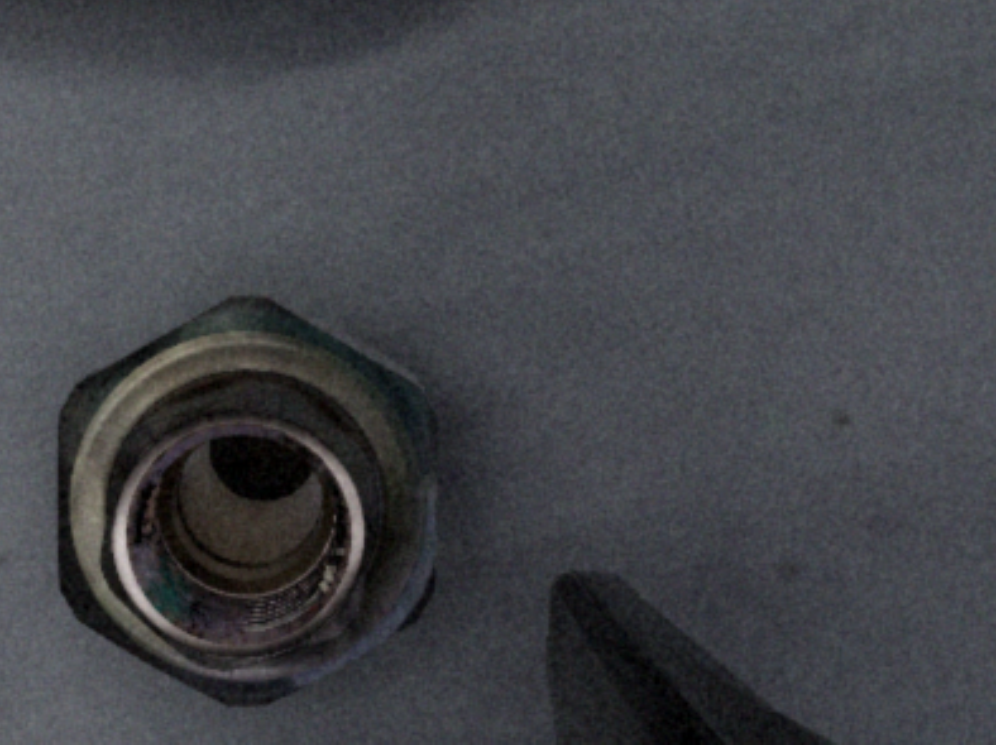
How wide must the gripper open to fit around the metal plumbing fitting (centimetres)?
Just about 3.9cm.
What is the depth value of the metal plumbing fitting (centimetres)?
It's 16.3cm away.
